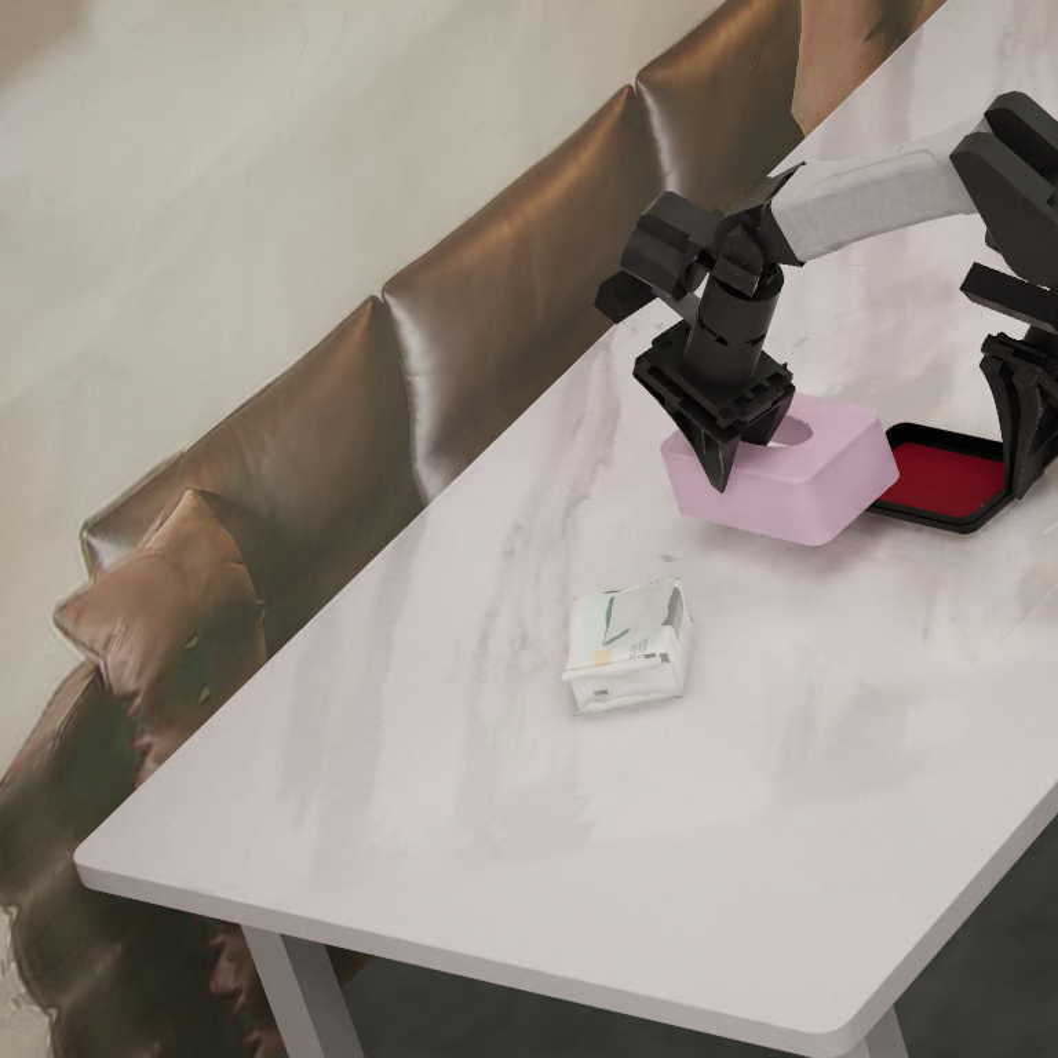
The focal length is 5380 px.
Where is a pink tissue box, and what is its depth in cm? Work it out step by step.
Pixel: (825, 434)
Edge pixels: (678, 509), (888, 442)
Apparent size = sqrt((888 - 678)^2 + (509 - 442)^2) = 220 px
Physical size ≈ 18.4 cm
Distance from the camera = focal length * physical size / apparent size = 5380 * 18.4 / 220 = 450.0 cm
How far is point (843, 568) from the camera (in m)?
4.260
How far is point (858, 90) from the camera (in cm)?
500.0
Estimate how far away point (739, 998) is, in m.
3.788
